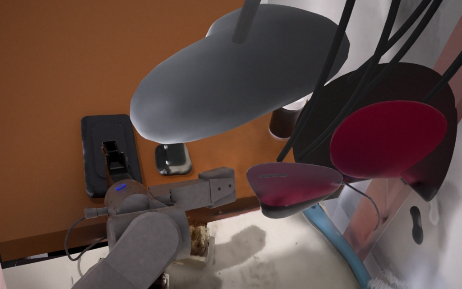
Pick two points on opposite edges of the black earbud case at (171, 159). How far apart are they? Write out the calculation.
Actual size ~ 5.6 cm
Endpoints: (154, 160), (189, 158)
Apparent size = sqrt((189 - 154)**2 + (160 - 158)**2) = 35 px
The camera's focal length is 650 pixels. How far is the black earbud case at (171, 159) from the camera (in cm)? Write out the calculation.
Distance from the camera = focal length * actual size / apparent size = 650 * 5.6 / 35 = 104.0 cm
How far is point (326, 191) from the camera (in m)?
0.760
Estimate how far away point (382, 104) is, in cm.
70.6
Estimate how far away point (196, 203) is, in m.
0.836
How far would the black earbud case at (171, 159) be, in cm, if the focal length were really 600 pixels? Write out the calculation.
Distance from the camera = focal length * actual size / apparent size = 600 * 5.6 / 35 = 96.0 cm
